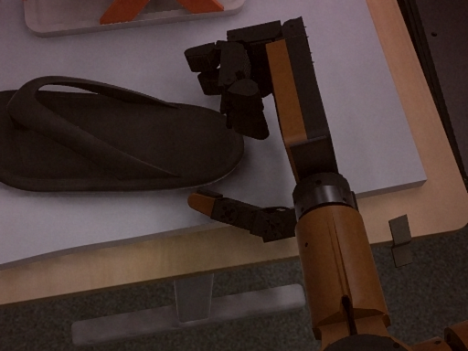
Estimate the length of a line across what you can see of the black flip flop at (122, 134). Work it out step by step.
Real size ≈ 10.8 cm
Endpoints: (122, 87), (122, 192)
Size in the image = 192 - 87 = 105 px
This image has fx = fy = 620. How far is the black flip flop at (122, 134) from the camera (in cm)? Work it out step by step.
Distance from the camera = focal length * real size / size in the image = 620 * 10.8 / 105 = 63.8 cm
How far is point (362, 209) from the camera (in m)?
0.67
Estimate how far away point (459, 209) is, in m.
0.68
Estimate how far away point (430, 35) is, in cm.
104.8
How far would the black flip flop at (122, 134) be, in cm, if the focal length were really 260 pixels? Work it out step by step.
Distance from the camera = focal length * real size / size in the image = 260 * 10.8 / 105 = 26.7 cm
